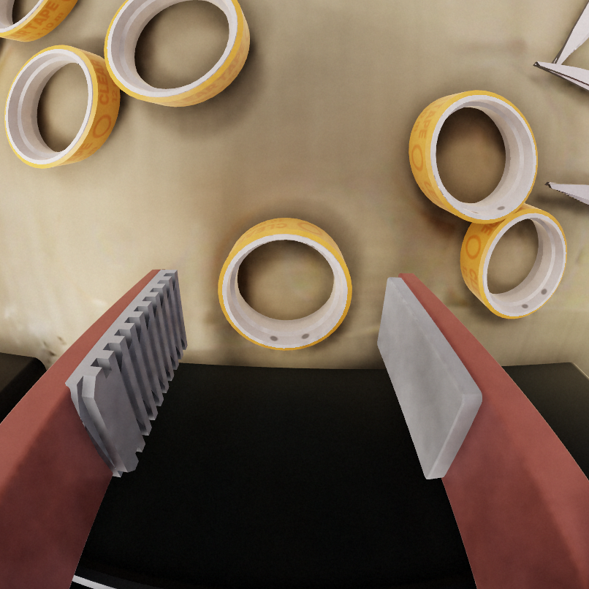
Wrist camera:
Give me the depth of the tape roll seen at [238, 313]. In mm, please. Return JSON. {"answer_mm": 91}
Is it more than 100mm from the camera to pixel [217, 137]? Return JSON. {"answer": false}
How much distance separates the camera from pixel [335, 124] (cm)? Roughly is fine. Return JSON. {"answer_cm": 8}
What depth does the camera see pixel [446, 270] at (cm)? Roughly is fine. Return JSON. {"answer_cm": 10}
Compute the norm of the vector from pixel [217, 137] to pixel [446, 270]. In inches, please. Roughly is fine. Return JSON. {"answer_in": 3}
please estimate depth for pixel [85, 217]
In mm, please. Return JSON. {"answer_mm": 88}
